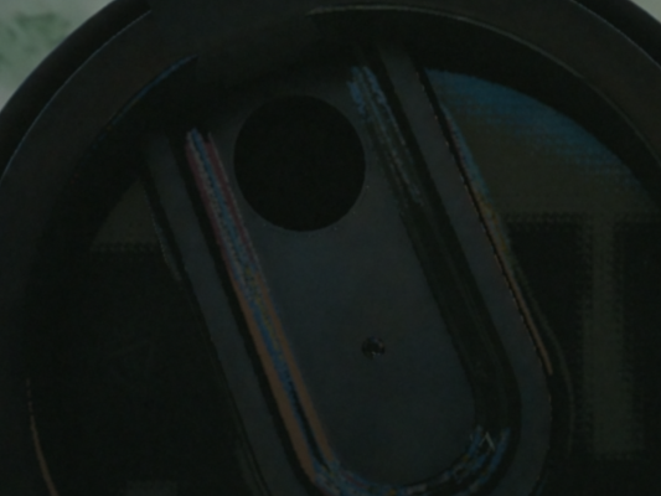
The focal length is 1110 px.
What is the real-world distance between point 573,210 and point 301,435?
0.031 meters

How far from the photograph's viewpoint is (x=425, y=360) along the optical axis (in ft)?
0.319

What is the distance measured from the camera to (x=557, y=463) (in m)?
0.093

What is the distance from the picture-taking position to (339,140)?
106 millimetres

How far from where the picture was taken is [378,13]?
98mm

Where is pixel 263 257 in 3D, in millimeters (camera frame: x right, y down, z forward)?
(-6, 1, 100)

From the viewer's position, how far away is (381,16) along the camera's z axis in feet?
0.322

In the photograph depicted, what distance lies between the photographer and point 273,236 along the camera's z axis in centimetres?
10.1

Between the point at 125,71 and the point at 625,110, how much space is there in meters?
0.043

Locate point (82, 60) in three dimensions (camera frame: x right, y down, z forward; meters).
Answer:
(-0.025, -0.019, 0.112)

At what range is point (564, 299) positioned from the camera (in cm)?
9.6

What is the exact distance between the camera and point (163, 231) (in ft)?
0.327

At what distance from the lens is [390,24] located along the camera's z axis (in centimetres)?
10.0

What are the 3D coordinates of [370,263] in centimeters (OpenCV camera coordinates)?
(0.4, 0.1, 10.0)

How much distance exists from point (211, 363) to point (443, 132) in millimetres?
29

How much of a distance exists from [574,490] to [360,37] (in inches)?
1.76

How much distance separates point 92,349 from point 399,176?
31mm
